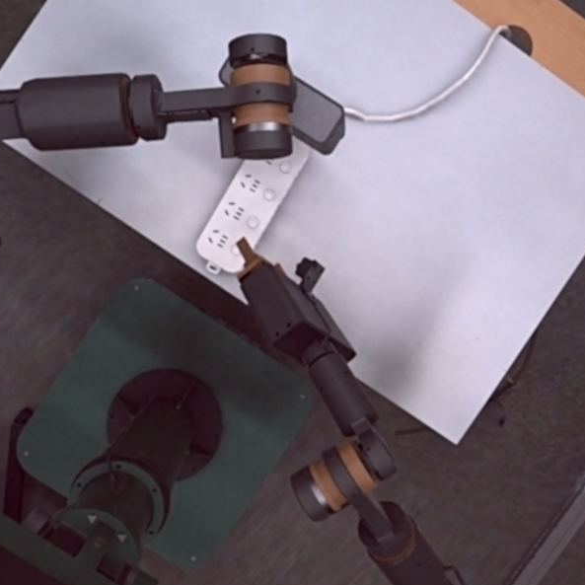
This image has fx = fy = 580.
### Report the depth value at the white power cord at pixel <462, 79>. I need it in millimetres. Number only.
781

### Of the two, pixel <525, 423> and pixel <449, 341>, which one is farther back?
pixel <525, 423>

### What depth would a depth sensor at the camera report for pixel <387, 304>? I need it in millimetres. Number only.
814

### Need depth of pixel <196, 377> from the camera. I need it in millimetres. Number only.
1260

